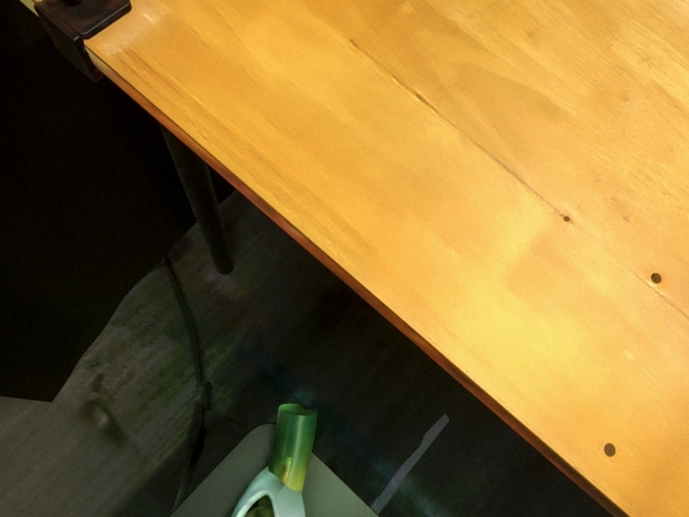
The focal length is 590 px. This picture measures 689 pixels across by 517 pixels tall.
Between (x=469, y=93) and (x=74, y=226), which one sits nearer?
(x=469, y=93)

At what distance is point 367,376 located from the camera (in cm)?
124.7

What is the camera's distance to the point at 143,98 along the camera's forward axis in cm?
43.9

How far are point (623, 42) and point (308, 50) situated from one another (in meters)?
0.265

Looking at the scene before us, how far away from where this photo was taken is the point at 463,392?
125.9 centimetres

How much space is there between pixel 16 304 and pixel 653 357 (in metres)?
0.815

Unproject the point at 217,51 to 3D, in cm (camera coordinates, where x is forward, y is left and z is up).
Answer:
(45.0, 9.6, 15.7)

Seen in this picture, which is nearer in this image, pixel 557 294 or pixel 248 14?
pixel 557 294

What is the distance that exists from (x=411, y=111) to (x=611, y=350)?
228 millimetres

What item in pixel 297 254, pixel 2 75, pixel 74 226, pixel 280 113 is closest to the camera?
pixel 280 113

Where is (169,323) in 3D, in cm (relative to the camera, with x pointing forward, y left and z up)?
(123.7, 36.4, -13.5)

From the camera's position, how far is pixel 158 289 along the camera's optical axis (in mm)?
1254

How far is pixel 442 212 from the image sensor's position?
432mm

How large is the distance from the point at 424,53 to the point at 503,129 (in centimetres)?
8.7

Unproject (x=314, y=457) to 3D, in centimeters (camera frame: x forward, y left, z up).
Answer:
(39.0, 2.0, -13.1)

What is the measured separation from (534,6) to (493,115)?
0.114 m

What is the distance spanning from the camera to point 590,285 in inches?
16.83

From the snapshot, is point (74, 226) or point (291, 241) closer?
point (74, 226)

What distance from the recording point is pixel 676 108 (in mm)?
479

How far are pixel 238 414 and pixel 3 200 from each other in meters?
0.593

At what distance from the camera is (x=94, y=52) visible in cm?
44.0

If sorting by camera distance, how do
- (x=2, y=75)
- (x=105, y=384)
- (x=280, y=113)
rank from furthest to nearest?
(x=105, y=384) > (x=2, y=75) > (x=280, y=113)

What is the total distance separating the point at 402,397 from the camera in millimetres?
1243
